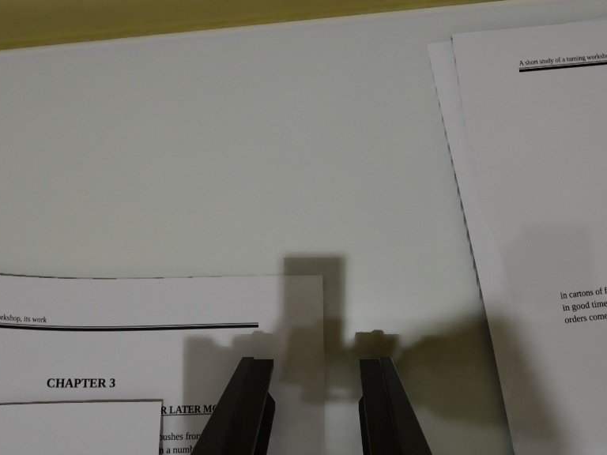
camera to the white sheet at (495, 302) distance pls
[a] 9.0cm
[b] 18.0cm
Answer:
b
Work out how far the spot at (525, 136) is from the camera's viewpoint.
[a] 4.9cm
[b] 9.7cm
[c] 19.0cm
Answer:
c
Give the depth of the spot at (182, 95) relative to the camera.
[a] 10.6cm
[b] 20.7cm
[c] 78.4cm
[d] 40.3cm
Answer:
b
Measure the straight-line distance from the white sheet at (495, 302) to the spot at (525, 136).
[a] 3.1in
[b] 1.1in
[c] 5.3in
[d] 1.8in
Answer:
a
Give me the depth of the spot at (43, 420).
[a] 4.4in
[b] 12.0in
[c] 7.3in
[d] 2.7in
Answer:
c
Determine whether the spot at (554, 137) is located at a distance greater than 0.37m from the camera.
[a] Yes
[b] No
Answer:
b
